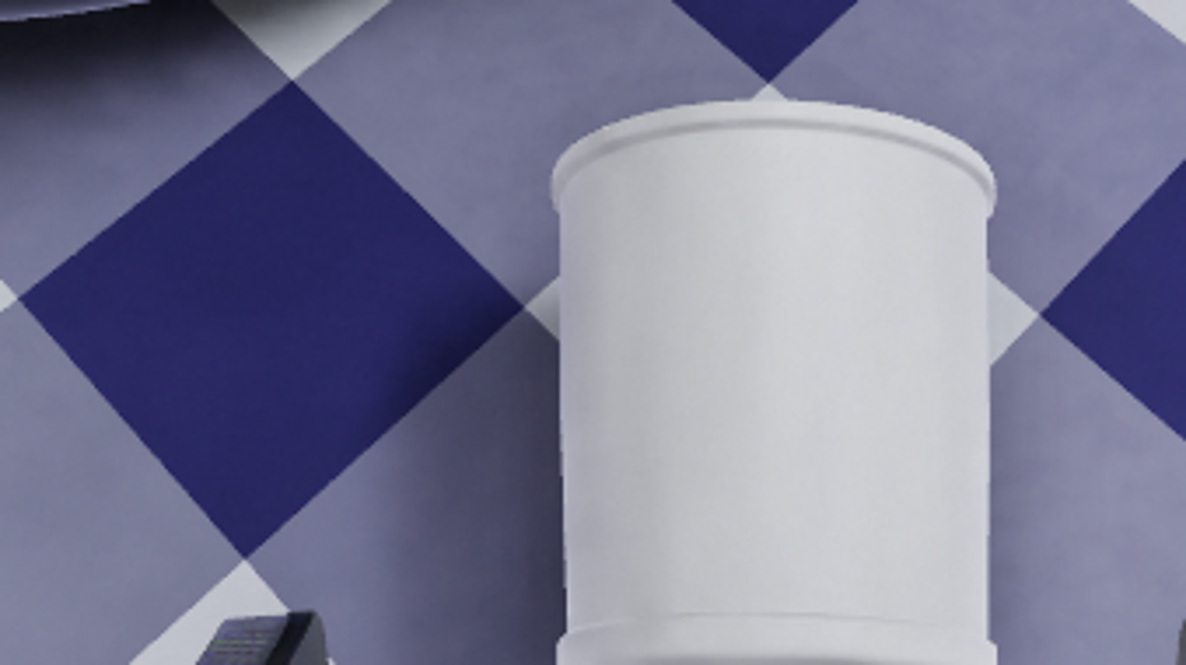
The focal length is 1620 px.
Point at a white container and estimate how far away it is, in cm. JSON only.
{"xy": [764, 628], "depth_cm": 13.3}
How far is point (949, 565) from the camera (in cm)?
14.2
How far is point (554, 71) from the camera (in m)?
0.202
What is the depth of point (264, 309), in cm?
18.8
